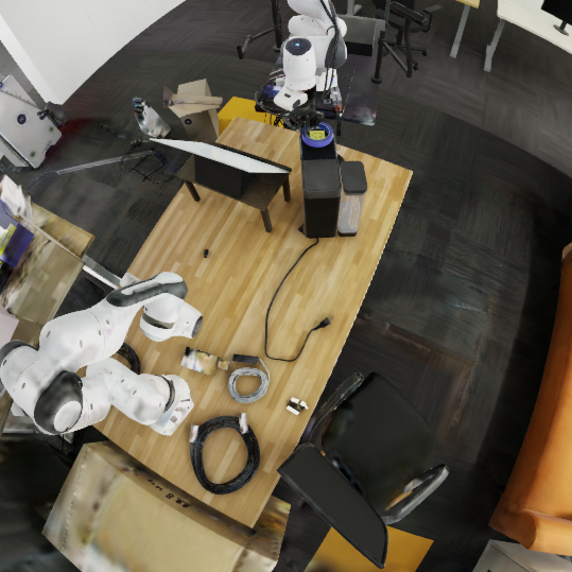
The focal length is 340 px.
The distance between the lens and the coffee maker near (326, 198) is 102.2 centimeters.
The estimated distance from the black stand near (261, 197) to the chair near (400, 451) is 113.7 centimeters.
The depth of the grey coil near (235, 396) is 108.4 centimeters.
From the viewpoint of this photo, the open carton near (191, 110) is 201.5 centimeters away.
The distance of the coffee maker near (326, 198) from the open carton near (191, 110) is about 155.4 centimeters.
